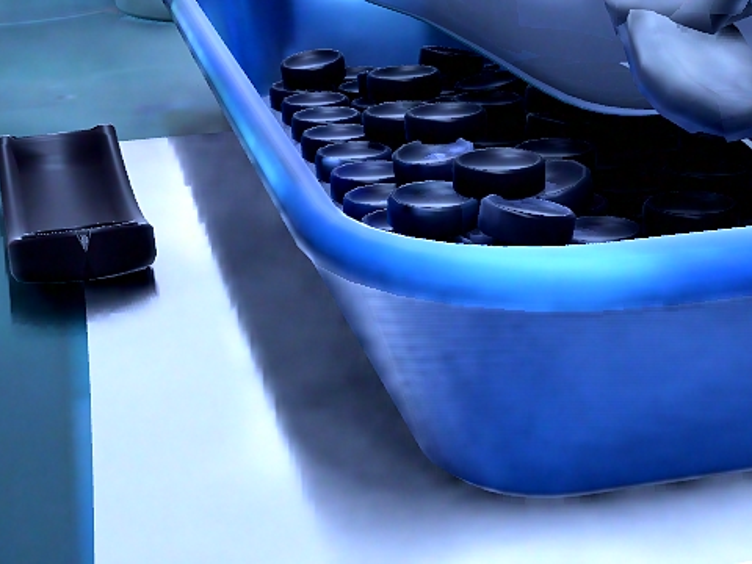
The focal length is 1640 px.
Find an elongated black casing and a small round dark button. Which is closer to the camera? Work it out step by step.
Elongated black casing: pixel (79, 210), depth: about 32.1 cm
Small round dark button: pixel (401, 88), depth: about 35.6 cm
Comparison: 32.1 < 35.6
Answer: elongated black casing
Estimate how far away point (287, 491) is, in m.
0.212
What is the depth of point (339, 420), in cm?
23.3
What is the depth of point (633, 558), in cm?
19.1
